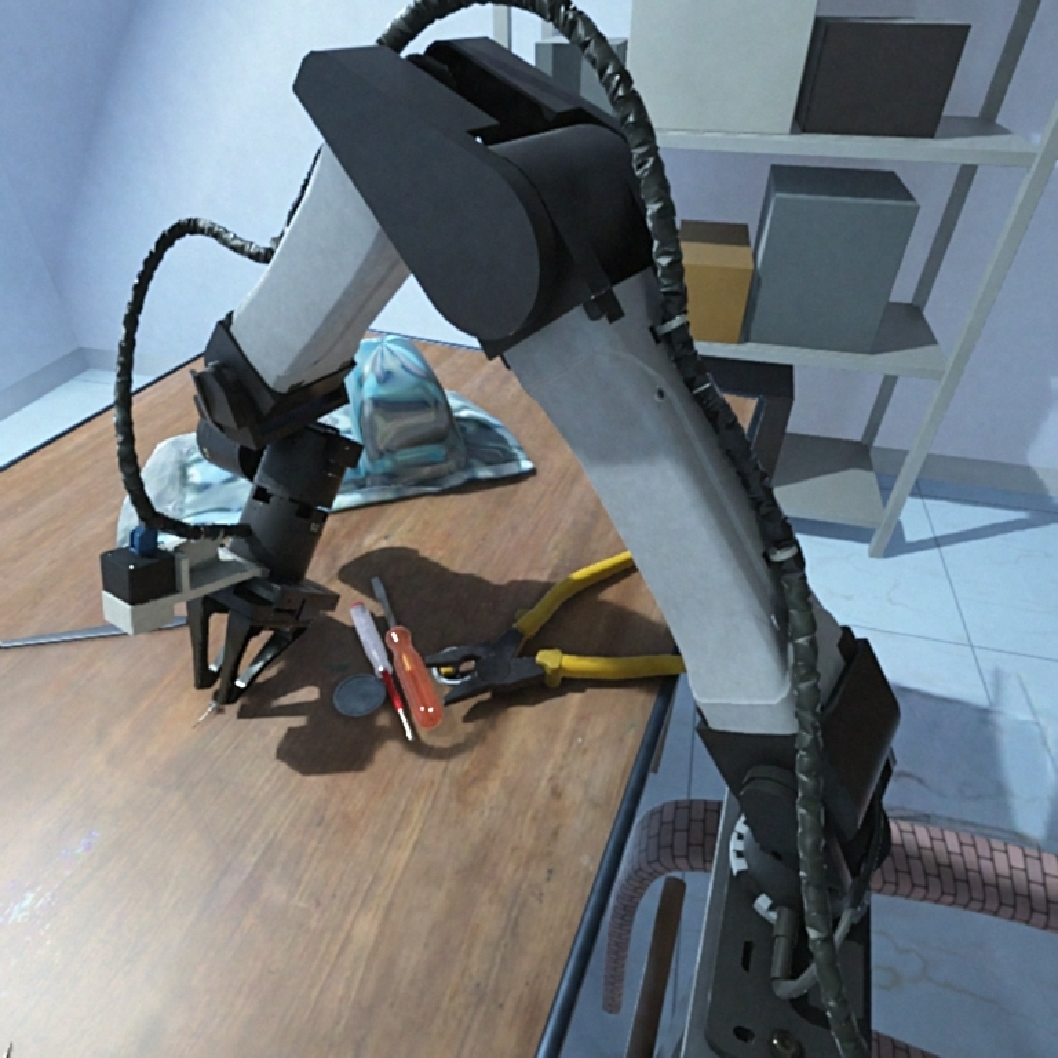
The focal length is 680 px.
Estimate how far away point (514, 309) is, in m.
0.24
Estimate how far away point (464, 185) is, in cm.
23.0
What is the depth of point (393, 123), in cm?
23.5
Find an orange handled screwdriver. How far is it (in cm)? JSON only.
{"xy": [423, 700], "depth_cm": 48.1}
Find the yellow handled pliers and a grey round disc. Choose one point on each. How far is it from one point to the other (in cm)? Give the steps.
Yellow handled pliers: pixel (506, 678), depth ~ 49.3 cm
Grey round disc: pixel (365, 686), depth ~ 51.1 cm
Difference in the image plane ~ 10.6 cm
Depth difference = 51.1 - 49.3 = 1.8 cm
Total distance = sqrt(difference in the image plane**2 + depth difference**2) = sqrt(10.6**2 + 1.8**2) = 10.8 cm
